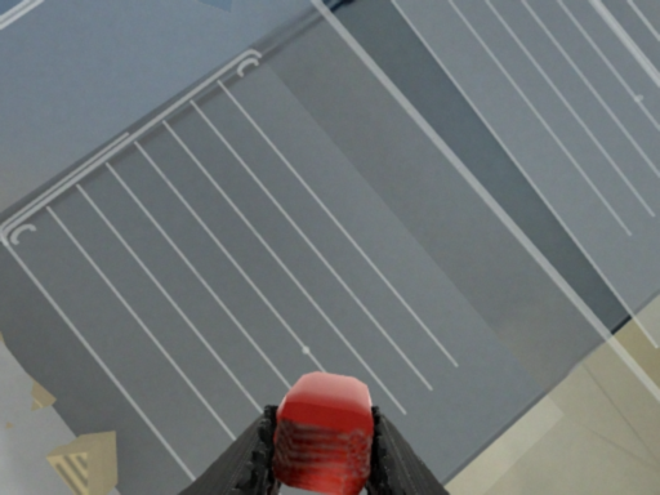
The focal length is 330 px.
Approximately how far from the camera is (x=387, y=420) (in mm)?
79

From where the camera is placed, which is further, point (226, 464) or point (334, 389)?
point (334, 389)

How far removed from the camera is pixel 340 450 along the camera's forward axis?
72 millimetres

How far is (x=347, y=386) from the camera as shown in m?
0.091

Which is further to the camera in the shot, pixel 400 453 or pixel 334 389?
pixel 334 389

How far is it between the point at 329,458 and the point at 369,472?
11mm

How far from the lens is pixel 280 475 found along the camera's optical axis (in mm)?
73

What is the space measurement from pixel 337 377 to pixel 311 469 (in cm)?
3.2

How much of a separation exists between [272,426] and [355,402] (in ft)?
0.064

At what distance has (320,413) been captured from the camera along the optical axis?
0.074 meters

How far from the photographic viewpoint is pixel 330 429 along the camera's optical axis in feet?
0.238

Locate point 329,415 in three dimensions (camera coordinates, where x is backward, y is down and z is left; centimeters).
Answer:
(-7.4, 3.8, 0.0)

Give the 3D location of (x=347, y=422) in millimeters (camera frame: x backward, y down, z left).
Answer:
(-73, 39, -4)

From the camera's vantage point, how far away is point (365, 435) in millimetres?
73

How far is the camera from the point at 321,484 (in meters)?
0.071
